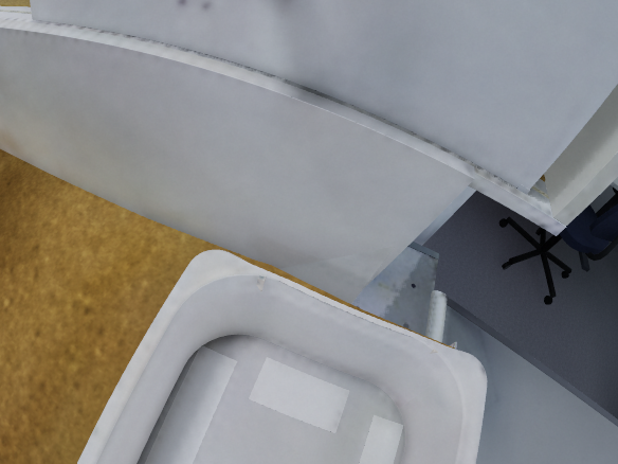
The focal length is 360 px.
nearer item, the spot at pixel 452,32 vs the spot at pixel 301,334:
spot at pixel 452,32
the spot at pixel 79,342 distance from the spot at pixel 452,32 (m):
0.431
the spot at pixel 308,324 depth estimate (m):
0.334
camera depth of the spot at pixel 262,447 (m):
0.302
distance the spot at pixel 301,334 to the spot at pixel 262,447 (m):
0.121
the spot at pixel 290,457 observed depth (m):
0.302
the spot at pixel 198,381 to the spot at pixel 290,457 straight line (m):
0.118
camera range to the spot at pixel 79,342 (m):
0.320
